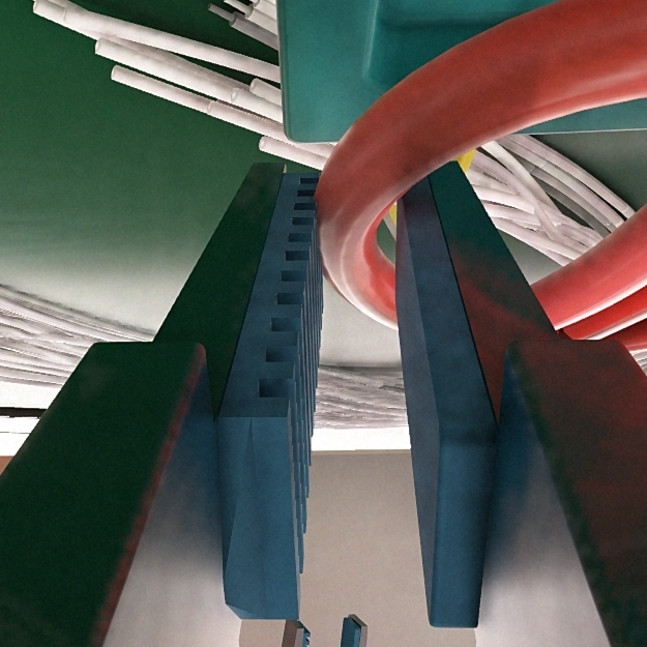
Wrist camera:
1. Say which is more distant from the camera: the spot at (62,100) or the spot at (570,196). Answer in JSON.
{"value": "spot at (570,196)"}
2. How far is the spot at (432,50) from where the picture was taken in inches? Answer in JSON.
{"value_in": 4.7}
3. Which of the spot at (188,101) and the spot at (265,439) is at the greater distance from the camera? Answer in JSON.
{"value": "spot at (188,101)"}
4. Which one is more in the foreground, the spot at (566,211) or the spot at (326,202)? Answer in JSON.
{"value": "spot at (326,202)"}
